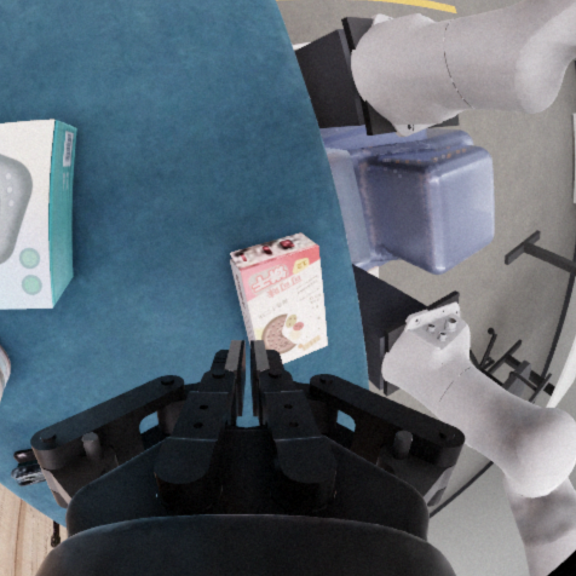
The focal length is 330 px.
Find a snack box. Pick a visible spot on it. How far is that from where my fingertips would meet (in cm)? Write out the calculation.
Where the fingertips would meet: at (247, 363), depth ≈ 15.8 cm
Snack box: at (276, 314), depth ≈ 39.8 cm
Ahead = object depth - fingertip depth = 39.8 - 15.8 = 24.0 cm
Right of the fingertips ≈ 3.0 cm
Down from the fingertips ≈ -2.3 cm
Total distance = sqrt(ahead^2 + right^2 + down^2) = sqrt(24.0^2 + 3.0^2 + (-2.3)^2) = 24.3 cm
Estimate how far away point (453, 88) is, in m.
0.24
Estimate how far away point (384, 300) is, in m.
0.65
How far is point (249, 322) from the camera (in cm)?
40.3
